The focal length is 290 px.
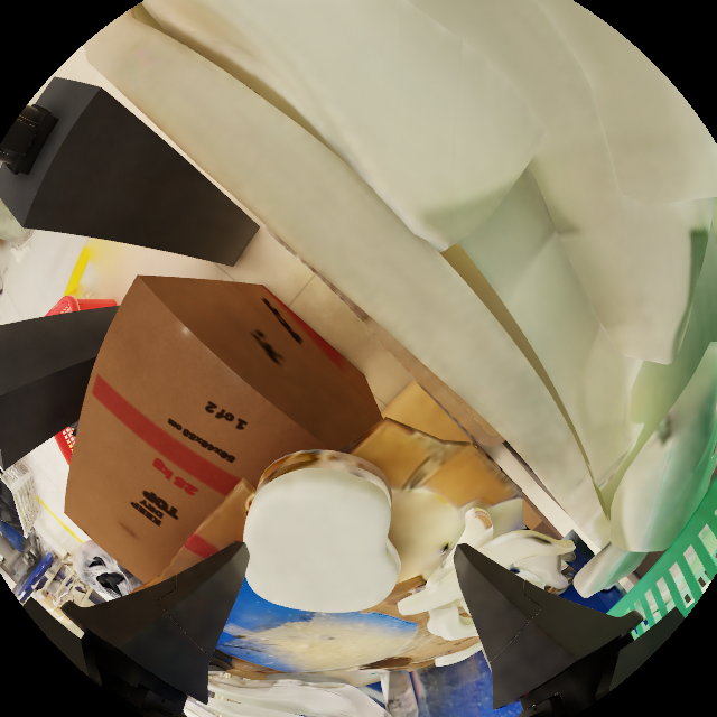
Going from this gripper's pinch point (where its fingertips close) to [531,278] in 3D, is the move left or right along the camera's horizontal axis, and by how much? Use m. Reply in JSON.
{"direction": "right", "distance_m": 0.073}

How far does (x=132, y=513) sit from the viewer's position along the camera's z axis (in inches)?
11.02

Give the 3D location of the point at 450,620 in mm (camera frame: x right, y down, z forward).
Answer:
(86, 243, 179)

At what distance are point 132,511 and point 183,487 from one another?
135 millimetres

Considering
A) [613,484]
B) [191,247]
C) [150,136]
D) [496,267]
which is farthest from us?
[191,247]

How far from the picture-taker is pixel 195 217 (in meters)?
0.41

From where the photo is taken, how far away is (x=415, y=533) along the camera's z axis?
7.78 inches

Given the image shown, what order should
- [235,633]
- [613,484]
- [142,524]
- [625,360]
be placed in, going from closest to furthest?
[625,360] < [613,484] < [235,633] < [142,524]

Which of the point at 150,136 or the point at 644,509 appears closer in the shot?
the point at 644,509

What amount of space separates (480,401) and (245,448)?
0.810 ft

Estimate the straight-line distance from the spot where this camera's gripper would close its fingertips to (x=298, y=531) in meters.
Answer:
0.06

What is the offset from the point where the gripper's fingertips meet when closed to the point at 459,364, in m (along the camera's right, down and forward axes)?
(0.030, -0.078, -0.024)

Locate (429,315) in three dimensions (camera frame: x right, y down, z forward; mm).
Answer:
(17, -10, 68)

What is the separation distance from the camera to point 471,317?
0.07 meters

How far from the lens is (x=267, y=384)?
0.28 metres

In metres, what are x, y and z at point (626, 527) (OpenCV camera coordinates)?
(0.137, 0.086, 0.082)

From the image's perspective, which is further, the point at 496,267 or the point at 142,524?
the point at 142,524

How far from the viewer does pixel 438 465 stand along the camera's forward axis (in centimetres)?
18.3

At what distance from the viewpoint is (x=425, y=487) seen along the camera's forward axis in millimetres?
187

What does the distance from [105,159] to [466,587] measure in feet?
1.37

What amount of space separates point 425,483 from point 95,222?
0.42 meters

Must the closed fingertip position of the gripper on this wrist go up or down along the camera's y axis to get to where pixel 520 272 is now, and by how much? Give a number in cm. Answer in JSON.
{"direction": "up", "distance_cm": 11.3}

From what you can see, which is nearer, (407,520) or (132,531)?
(407,520)

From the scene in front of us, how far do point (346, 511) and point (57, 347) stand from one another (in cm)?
48.9

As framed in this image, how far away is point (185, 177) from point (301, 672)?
0.82m

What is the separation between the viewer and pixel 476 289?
0.366 ft

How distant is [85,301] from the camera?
0.57 metres
